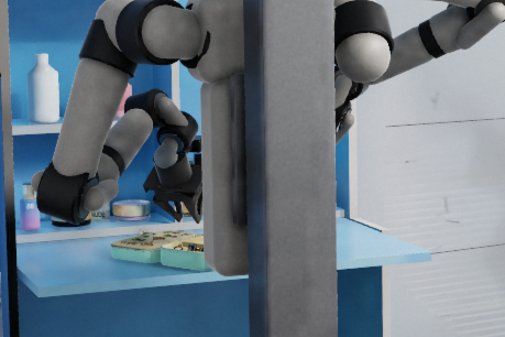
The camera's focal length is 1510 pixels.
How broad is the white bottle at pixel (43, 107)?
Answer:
roughly 0.06m
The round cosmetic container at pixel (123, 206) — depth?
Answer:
roughly 2.86m
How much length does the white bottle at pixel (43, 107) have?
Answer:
roughly 0.13m
